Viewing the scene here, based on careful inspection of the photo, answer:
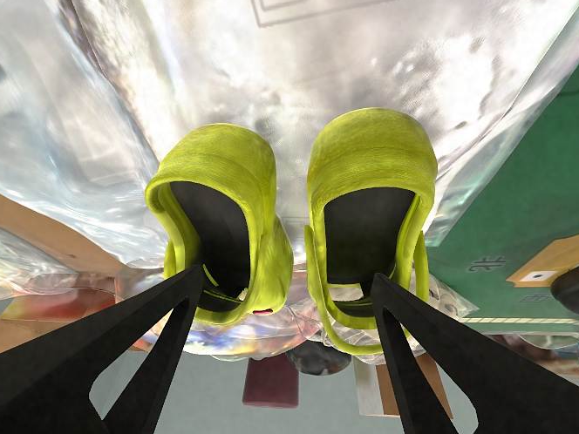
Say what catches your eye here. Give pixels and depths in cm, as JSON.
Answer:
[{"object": "clear plastic bag", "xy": [64, 146], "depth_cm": 22.9}, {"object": "lime green clog", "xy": [350, 184], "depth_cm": 13.5}]

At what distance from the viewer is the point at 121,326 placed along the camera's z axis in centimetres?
6.4

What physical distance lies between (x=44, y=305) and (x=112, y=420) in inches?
28.92

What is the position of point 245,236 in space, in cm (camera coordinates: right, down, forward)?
(-4.8, 2.0, 25.6)

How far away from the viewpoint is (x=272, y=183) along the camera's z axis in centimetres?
20.9

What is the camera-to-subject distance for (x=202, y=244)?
269mm

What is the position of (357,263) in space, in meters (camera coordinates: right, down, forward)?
(0.086, 0.058, 0.307)

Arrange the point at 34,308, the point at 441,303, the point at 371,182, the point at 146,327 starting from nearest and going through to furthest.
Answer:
the point at 146,327 → the point at 371,182 → the point at 441,303 → the point at 34,308

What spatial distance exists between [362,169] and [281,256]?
174 mm

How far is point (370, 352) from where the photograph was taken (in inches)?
6.94

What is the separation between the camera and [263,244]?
8.49 inches

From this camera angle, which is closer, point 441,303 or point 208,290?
point 208,290

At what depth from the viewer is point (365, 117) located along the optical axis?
0.15 meters

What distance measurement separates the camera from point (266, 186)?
0.629ft

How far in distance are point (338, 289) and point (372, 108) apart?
0.44 m

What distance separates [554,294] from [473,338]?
661mm

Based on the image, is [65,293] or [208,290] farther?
[65,293]

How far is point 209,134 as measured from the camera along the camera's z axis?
0.18 m
